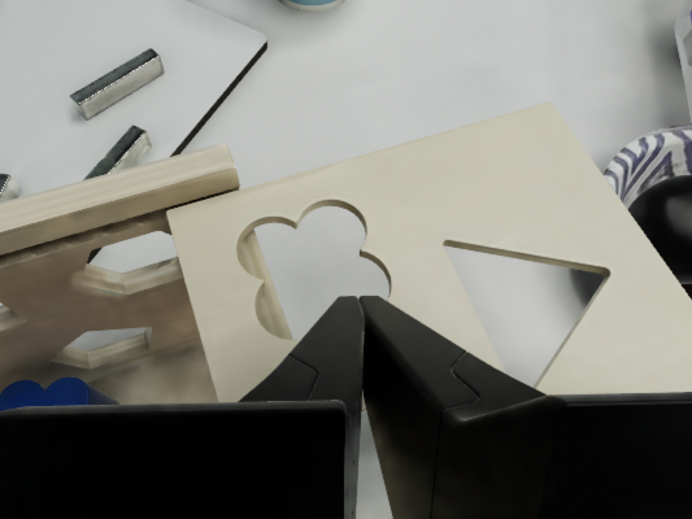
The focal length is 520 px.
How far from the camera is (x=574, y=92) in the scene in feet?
1.197

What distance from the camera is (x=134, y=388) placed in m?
0.253

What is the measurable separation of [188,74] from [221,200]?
0.734 ft

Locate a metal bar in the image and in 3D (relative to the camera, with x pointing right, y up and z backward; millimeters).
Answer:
(111, 82), at (-144, 109, -316)

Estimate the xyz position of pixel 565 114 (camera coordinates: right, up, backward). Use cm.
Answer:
(14.6, 9.7, -35.6)

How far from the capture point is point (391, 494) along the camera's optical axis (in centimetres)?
8.5

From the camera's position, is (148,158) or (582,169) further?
(148,158)

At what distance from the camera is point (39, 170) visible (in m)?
0.303

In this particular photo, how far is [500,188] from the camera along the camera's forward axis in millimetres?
164

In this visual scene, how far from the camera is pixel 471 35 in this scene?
0.384m

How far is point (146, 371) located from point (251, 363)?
0.146 meters

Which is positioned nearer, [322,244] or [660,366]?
[660,366]

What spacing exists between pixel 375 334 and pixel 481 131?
10.9 centimetres

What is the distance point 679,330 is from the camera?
0.147 metres

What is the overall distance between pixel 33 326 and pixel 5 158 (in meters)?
0.171

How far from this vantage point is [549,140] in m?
0.174

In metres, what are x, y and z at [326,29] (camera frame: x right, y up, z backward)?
(-0.014, 0.167, -0.378)

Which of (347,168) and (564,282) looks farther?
(564,282)
